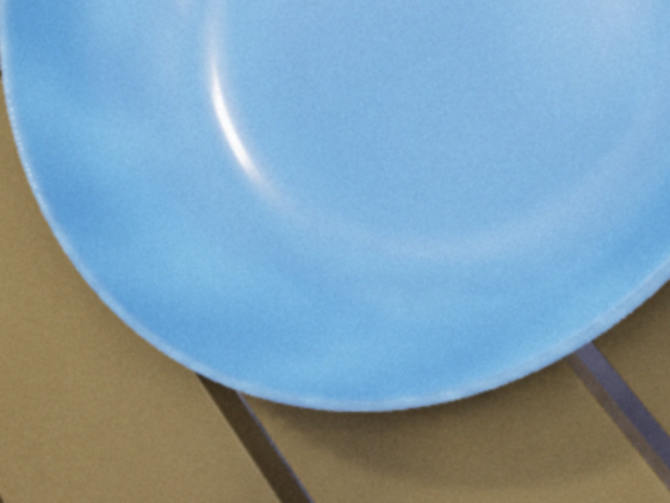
Which is nearer in depth, pixel [589, 105] or pixel [123, 11]?
pixel [589, 105]
I'd like the distance from the camera to pixel [286, 388].
about 16.8 cm
Is the camera closer to pixel [359, 286] than to pixel [40, 278]?
yes
What's the z-distance of pixel [130, 2] from the camera?
about 21.0 cm
From the camera, how far is pixel [119, 55]?
about 20.8 cm
How far from pixel [589, 105] is pixel [119, 55]?
about 8.5 cm
